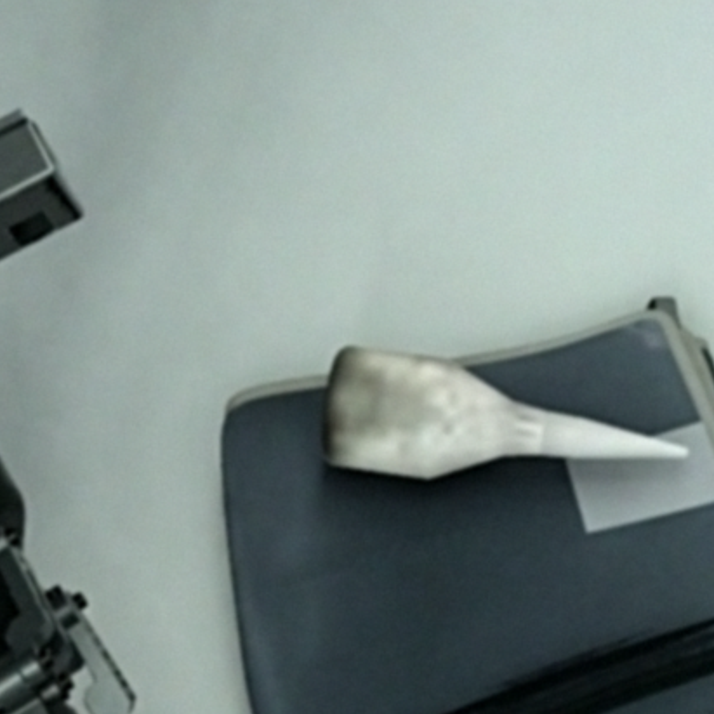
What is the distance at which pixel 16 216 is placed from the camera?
2.669ft

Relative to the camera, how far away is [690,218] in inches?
39.49

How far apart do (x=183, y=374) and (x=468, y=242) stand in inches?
4.89

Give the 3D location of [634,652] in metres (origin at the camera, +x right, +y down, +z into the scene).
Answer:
(0.094, 0.100, 0.871)

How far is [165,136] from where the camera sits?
1.06 metres

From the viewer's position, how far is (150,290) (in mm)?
1016

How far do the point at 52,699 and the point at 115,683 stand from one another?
8.0 cm

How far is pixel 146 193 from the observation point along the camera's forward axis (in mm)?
1043

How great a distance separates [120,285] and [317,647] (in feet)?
0.66

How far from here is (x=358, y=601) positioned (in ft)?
2.94

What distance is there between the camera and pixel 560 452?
900mm

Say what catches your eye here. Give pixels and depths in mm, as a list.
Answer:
- small bottle (421, 419): 891 mm

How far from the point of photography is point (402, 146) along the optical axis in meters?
1.04

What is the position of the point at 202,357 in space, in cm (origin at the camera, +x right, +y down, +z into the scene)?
(-6.0, 0.0, 99.5)

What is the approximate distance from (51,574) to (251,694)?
10.3cm
